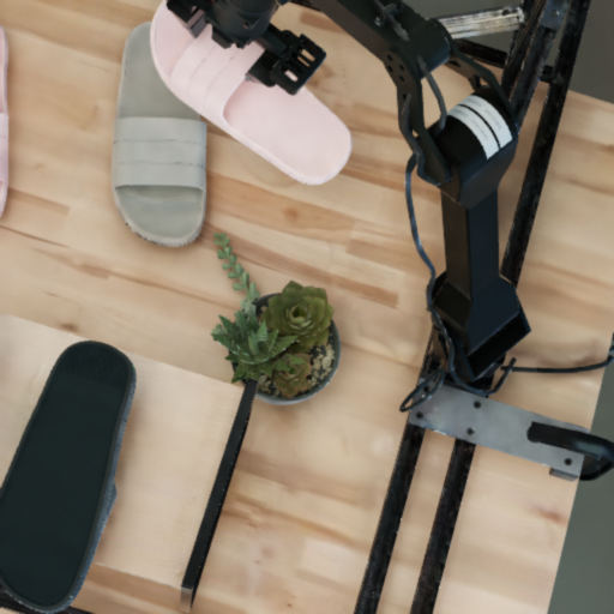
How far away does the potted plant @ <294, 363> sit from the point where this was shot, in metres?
1.50 m

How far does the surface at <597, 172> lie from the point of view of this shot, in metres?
1.69 m

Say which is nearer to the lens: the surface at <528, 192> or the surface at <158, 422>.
the surface at <158, 422>

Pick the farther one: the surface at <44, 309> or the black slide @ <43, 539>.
the surface at <44, 309>

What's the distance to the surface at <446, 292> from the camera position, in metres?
1.43 m

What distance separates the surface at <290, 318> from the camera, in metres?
1.52 m

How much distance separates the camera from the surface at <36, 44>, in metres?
1.66 m

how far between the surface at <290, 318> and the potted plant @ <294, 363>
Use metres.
0.05 m

